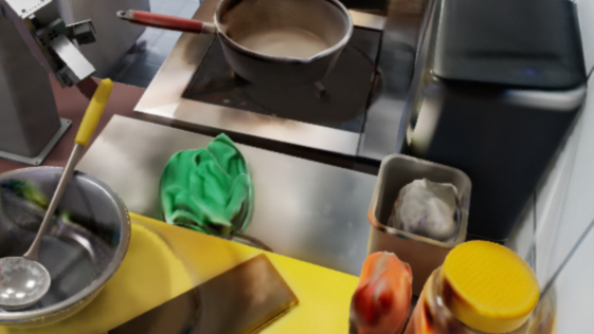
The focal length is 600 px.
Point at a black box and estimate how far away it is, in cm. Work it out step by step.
Location: (513, 77)
Opposite edges: (411, 85), (568, 130)
Size in the image = sqrt((568 - 411)^2 + (130 - 85)^2) = 163 px
Real size ≈ 14.7 cm
Distance = focal length * real size / size in the image = 600 * 14.7 / 163 = 54.1 cm
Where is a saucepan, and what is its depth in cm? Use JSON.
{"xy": [263, 34], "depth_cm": 106.0}
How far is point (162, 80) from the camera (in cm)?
98.1
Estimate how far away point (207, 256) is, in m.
0.721
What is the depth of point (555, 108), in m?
0.480
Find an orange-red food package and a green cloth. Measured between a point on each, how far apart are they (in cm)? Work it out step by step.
Orange-red food package: pixel (371, 317), depth ≈ 45.7 cm
Green cloth: pixel (207, 203), depth ≈ 77.7 cm
Difference in the image plane ≈ 16.3 cm
Depth difference = 77.7 - 45.7 = 32.0 cm
Straight-line distance = sqrt(difference in the image plane^2 + depth difference^2) = sqrt(16.3^2 + 32.0^2) = 35.9 cm
